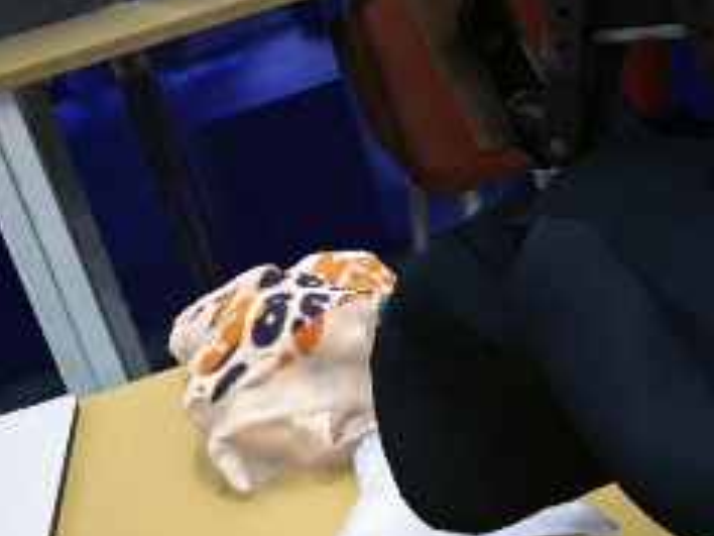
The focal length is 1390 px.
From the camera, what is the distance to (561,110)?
0.37 m

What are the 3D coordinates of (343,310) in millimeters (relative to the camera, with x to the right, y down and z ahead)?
(-6, 21, 686)

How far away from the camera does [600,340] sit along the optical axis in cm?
31.7

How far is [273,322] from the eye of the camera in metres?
0.69

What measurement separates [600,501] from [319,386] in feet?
0.56

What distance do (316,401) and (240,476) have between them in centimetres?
5.2

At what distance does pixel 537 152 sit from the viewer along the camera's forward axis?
388 millimetres

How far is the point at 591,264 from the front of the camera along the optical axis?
12.81 inches

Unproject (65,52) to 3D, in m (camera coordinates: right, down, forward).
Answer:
(-0.454, -0.335, 2.240)

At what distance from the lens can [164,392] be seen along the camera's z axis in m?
0.84

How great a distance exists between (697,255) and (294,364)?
0.36 meters

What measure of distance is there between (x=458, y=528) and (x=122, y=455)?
37.2 centimetres

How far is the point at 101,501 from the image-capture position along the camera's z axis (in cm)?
72.8

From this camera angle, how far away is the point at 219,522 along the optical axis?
0.67 metres

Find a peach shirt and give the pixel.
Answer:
[279, 340]
